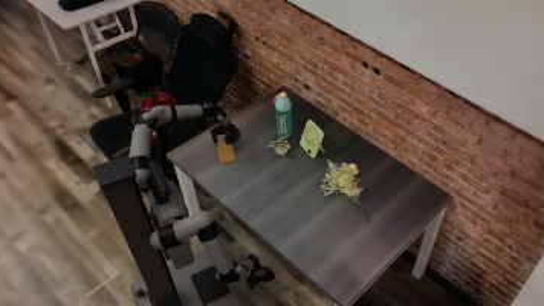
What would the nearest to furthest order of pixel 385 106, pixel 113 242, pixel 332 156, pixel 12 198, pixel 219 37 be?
pixel 385 106
pixel 332 156
pixel 219 37
pixel 113 242
pixel 12 198

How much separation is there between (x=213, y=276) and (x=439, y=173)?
132.9 cm

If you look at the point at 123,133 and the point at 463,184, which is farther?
the point at 123,133

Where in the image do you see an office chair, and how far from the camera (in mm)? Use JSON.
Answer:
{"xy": [194, 65], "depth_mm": 3219}

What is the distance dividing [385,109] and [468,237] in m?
0.799

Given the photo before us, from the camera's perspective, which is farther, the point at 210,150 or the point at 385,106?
the point at 210,150

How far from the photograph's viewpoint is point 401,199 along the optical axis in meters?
2.335

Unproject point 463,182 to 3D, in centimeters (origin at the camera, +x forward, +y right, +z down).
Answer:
(223.9, 92.0, 14.4)

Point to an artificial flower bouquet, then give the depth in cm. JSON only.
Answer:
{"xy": [347, 175], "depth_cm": 233.3}

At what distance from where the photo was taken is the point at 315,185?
7.954 ft

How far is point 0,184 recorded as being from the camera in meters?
3.563

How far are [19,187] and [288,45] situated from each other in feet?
6.728

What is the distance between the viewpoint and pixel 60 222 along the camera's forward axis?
3318 millimetres

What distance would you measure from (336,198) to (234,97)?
1446 millimetres

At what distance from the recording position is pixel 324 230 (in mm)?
2237

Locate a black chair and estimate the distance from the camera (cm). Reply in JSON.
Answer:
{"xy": [155, 40], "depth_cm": 368.7}

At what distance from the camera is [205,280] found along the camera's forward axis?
2.720 meters

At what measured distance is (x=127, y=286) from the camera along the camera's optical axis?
117.01 inches

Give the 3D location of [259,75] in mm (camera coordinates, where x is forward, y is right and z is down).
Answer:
(3156, -71, -486)

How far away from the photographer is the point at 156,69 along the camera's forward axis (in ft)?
11.795
